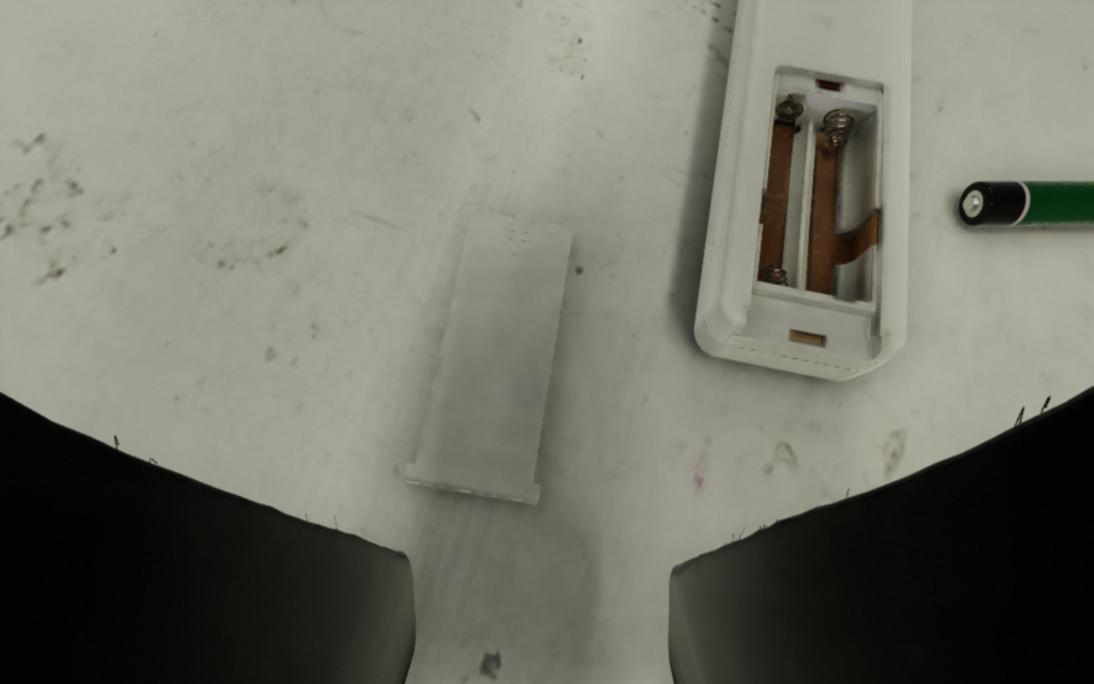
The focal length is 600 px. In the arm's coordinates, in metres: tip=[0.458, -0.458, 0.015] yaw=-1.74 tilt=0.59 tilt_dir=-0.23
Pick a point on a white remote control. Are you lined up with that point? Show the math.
White remote control: pixel (829, 118)
Spot straight below the gripper: (530, 542)
Offset right in the picture ≈ 0.064 m
Offset up in the picture ≈ 0.089 m
Picture right, in the arm's axes = (cos(yaw), sin(yaw)) = (cos(-1.74), sin(-1.74)) = (-0.168, -0.986)
Picture up, in the arm's axes = (-sin(yaw), cos(yaw)) = (0.986, -0.168)
Move = offset right × picture right + offset up × picture up = 0.064 × (-0.168, -0.986) + 0.089 × (0.986, -0.168) = (0.077, -0.078) m
Target = tip + move = (0.458, -0.458) + (0.077, -0.078) = (0.535, -0.536) m
Length of the move = √(0.077² + (-0.078)²) = 0.110 m
Lined up (within 0.02 m)? 0.110 ≥ 0.02, so no
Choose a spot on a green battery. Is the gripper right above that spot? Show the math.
Green battery: pixel (1056, 197)
Spot straight below the gripper: (530, 542)
Offset right in the picture ≈ 0.117 m
Offset up in the picture ≈ 0.074 m
Picture right, in the arm's axes = (cos(yaw), sin(yaw)) = (cos(-1.74), sin(-1.74)) = (-0.168, -0.986)
Picture up, in the arm's axes = (-sin(yaw), cos(yaw)) = (0.986, -0.168)
Move = offset right × picture right + offset up × picture up = 0.117 × (-0.168, -0.986) + 0.074 × (0.986, -0.168) = (0.053, -0.128) m
Target = tip + move = (0.458, -0.458) + (0.053, -0.128) = (0.511, -0.586) m
Length of the move = √(0.053² + (-0.128)²) = 0.139 m
Lined up (within 0.02 m)? 0.139 ≥ 0.02, so no
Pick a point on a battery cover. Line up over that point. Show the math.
Battery cover: pixel (469, 382)
Spot straight below the gripper: (530, 542)
Offset right in the picture ≈ -0.014 m
Offset up in the picture ≈ 0.032 m
Picture right, in the arm's axes = (cos(yaw), sin(yaw)) = (cos(-1.74), sin(-1.74)) = (-0.168, -0.986)
Picture up, in the arm's axes = (-sin(yaw), cos(yaw)) = (0.986, -0.168)
Move = offset right × picture right + offset up × picture up = -0.014 × (-0.168, -0.986) + 0.032 × (0.986, -0.168) = (0.034, 0.008) m
Target = tip + move = (0.458, -0.458) + (0.034, 0.008) = (0.492, -0.450) m
Length of the move = √(0.034² + 0.008²) = 0.035 m
Lined up to begin with (within 0.02 m)? 0.035 ≥ 0.02, so no
